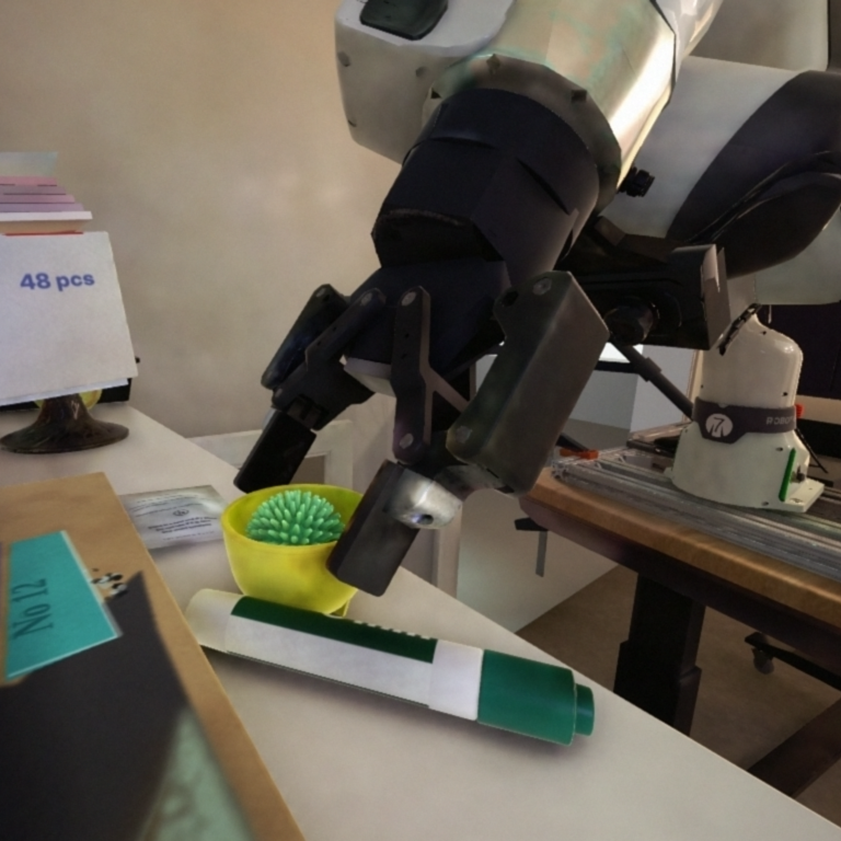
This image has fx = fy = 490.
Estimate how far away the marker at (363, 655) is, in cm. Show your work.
True size ≈ 9.1 cm
Opposite edges: (185, 611), (479, 685)
Size in the image = √((479 - 185)² + (685 - 611)²) = 303 px
Distance from the camera = focal length × true size / size in the image = 490 × 9.1 / 303 = 14.7 cm
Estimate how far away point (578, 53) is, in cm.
16.2
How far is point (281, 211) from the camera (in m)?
0.933
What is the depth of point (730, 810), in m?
0.113
